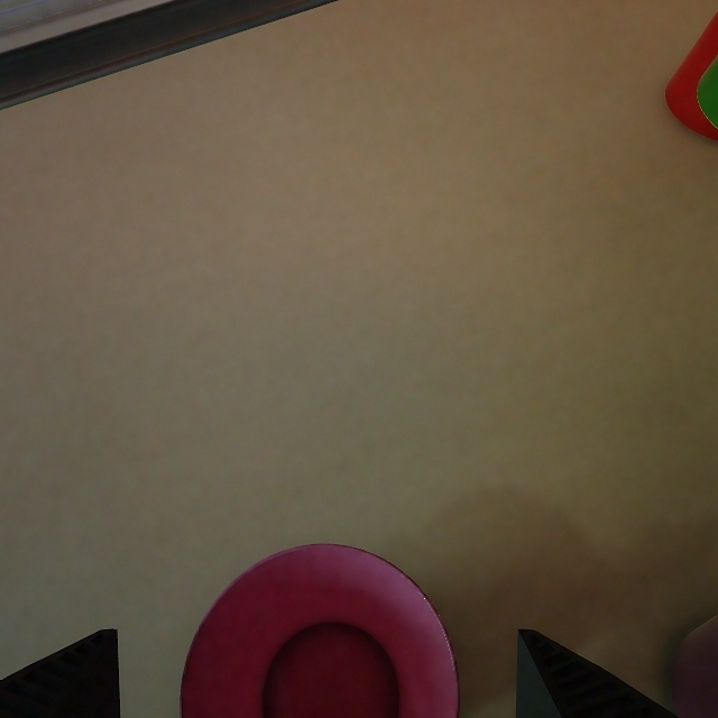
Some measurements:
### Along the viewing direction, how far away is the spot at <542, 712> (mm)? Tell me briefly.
I'd estimate 149 mm.

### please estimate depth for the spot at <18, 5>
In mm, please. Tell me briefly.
Maybe 392 mm.

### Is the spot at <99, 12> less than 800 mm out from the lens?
Yes

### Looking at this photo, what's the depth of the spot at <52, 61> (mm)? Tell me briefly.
It's about 425 mm away.

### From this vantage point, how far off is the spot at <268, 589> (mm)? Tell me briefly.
Its depth is about 205 mm.

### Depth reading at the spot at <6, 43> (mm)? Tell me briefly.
404 mm or so.

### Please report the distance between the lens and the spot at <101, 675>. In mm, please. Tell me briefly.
161 mm, roughly.

